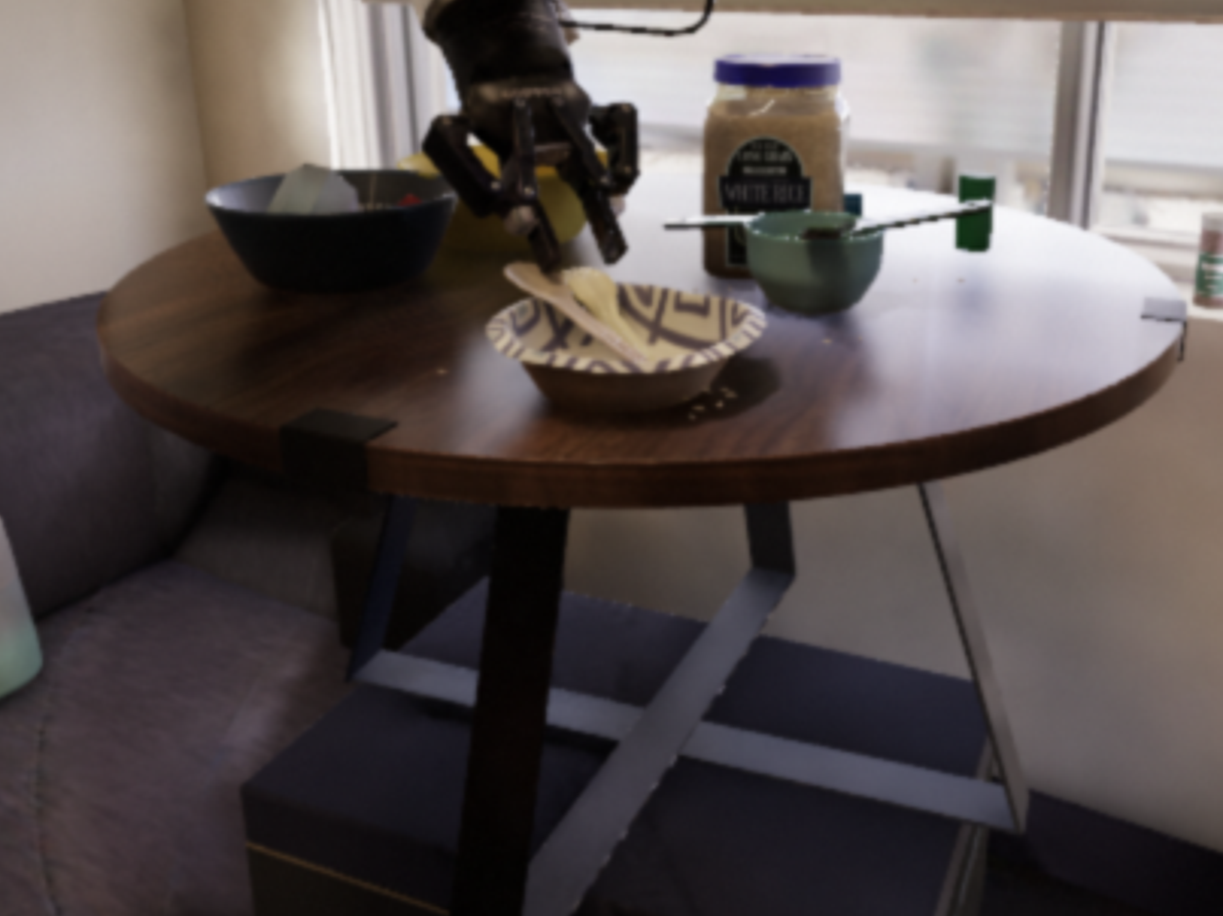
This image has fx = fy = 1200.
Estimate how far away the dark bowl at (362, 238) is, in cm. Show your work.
True size ≈ 14.6 cm
Edges: (221, 233), (445, 233)
Size in pixels = 445 - 221 = 224 px
Distance = focal length × true size / size in pixels = 1200 × 14.6 / 224 = 78.2 cm
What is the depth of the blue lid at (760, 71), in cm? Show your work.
True size ≈ 9.2 cm
Edges: (713, 71), (843, 71)
Size in pixels = 843 - 713 = 130 px
Distance = focal length × true size / size in pixels = 1200 × 9.2 / 130 = 84.9 cm
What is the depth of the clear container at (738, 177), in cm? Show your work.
True size ≈ 9.9 cm
Edges: (704, 151), (845, 151)
Size in pixels = 845 - 704 = 141 px
Distance = focal length × true size / size in pixels = 1200 × 9.9 / 141 = 84.3 cm
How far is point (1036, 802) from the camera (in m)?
1.75
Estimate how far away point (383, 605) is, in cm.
112.9
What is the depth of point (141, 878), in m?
1.20
